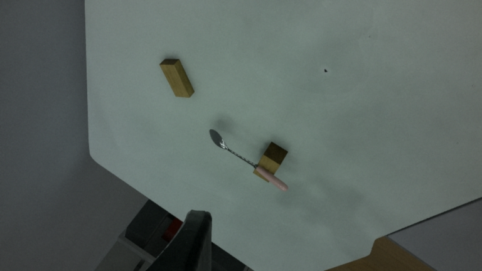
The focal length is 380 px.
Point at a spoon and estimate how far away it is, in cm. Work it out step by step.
Pixel: (221, 143)
Edges: (209, 133), (286, 191)
Size in the image = √((286 - 209)² + (191 - 133)²) = 96 px
True size ≈ 14.2 cm
Distance = focal length · true size / size in the image = 380 · 14.2 / 96 = 56.2 cm
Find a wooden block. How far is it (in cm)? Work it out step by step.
Pixel: (176, 80)
Edges: (167, 59), (187, 97)
Size in the image = √((187 - 167)² + (97 - 59)²) = 43 px
True size ≈ 6.1 cm
Distance = focal length · true size / size in the image = 380 · 6.1 / 43 = 53.9 cm
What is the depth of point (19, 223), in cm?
84.8
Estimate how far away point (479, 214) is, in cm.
114.6
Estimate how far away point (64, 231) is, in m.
1.226
